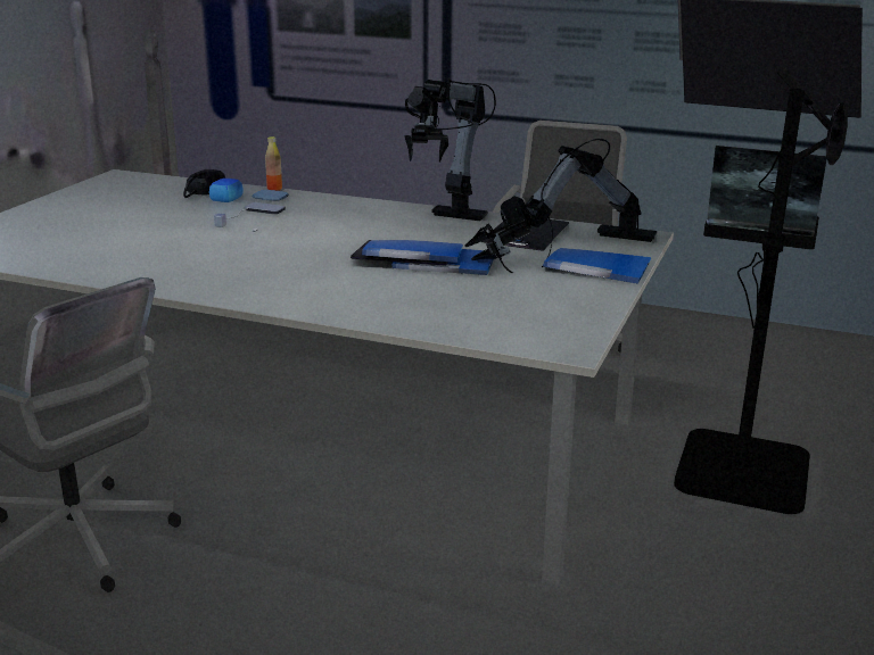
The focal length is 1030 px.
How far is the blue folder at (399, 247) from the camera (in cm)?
335.0
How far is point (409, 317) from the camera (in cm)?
293.3
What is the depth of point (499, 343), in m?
2.775
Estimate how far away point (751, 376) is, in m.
3.394
